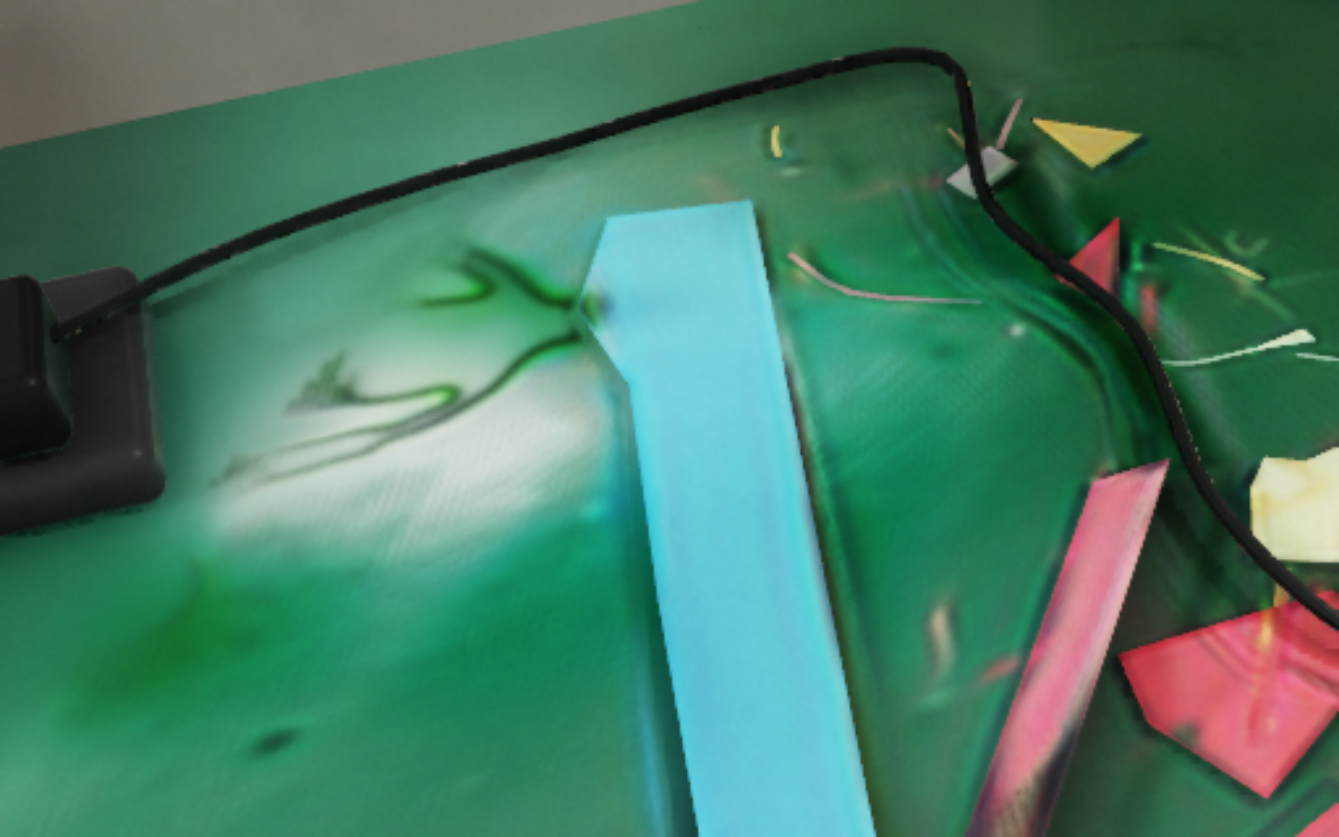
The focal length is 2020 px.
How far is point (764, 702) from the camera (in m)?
0.410
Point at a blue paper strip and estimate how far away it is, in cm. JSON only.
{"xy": [678, 325], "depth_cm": 47.1}
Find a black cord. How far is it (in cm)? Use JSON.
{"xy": [1057, 262], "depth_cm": 46.4}
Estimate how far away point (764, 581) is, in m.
0.427
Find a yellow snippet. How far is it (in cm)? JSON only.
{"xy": [1091, 145], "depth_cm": 49.4}
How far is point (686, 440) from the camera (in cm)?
45.1
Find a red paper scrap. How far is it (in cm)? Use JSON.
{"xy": [1282, 697], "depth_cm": 40.6}
